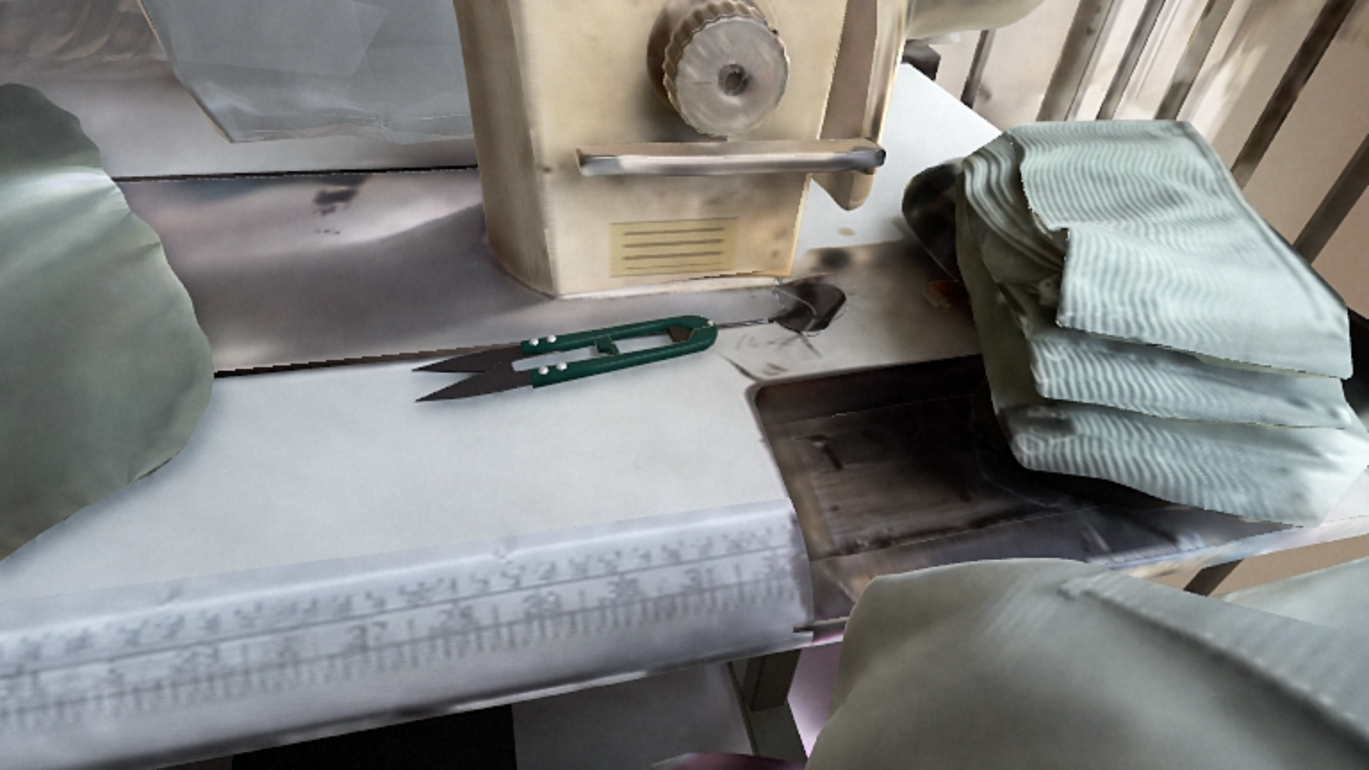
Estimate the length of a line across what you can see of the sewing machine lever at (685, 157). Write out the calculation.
Actual size ≈ 12.6 cm
Edge pixels: (576, 159), (885, 155)
Size in the image = √((885 - 576)² + (159 - 155)²) = 309 px
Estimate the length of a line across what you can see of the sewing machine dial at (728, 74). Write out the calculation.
Actual size ≈ 4.7 cm
Edge pixels: (679, 25), (769, 115)
Size in the image = √((769 - 679)² + (115 - 25)²) = 127 px
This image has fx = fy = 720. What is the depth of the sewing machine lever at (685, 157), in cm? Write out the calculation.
Depth = focal length · actual size / size in the image = 720 · 12.6 / 309 = 29.4 cm
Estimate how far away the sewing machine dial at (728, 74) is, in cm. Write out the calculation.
Depth = focal length · actual size / size in the image = 720 · 4.7 / 127 = 26.6 cm
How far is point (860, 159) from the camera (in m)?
0.294
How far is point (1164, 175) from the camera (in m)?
0.312
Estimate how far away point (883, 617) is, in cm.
17.4
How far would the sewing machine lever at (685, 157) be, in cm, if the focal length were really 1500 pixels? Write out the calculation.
Depth = focal length · actual size / size in the image = 1500 · 12.6 / 309 = 61.2 cm
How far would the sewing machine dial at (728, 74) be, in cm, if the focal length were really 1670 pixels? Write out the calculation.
Depth = focal length · actual size / size in the image = 1670 · 4.7 / 127 = 61.8 cm
